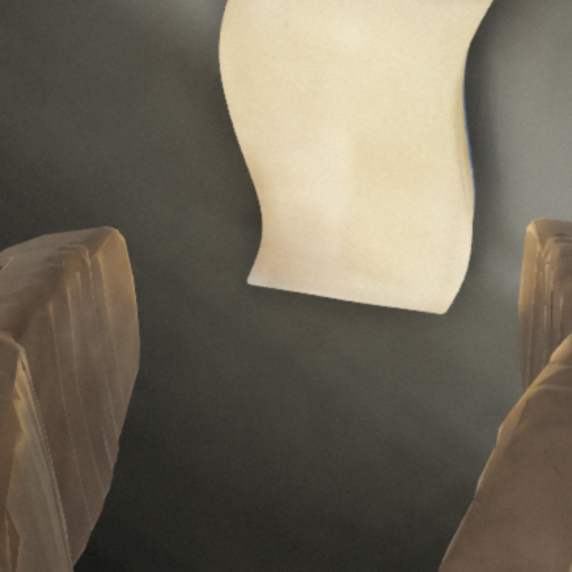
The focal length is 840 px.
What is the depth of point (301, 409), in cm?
36.6
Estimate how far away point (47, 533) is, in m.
0.069
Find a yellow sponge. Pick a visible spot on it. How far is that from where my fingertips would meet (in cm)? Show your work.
Where the fingertips would meet: pixel (328, 306), depth ≈ 13.6 cm
Yellow sponge: pixel (381, 118), depth ≈ 24.6 cm
Ahead = object depth - fingertip depth = 24.6 - 13.6 = 11.0 cm
Right of the fingertips ≈ 0.5 cm
Down from the fingertips ≈ -4.8 cm
Total distance = √(ahead² + right² + down²) = √(11.0² + 0.5² + (-4.8)²) = 12.0 cm
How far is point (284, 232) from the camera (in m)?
0.273
